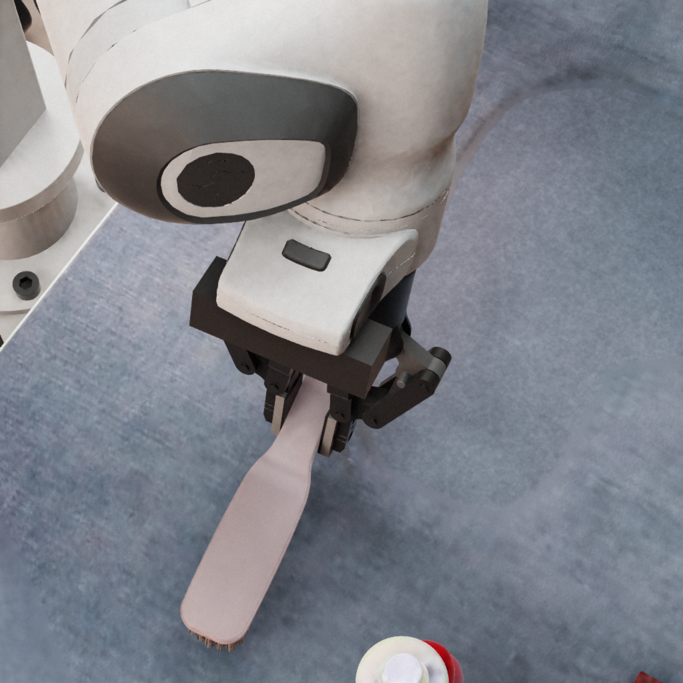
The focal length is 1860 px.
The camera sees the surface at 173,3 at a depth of 75.6 cm.
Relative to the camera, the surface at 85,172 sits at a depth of 171.3 cm.
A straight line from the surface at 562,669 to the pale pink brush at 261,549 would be 18.3 cm long.
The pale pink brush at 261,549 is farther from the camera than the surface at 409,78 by 22.0 cm.
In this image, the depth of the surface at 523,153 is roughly 114.5 cm.
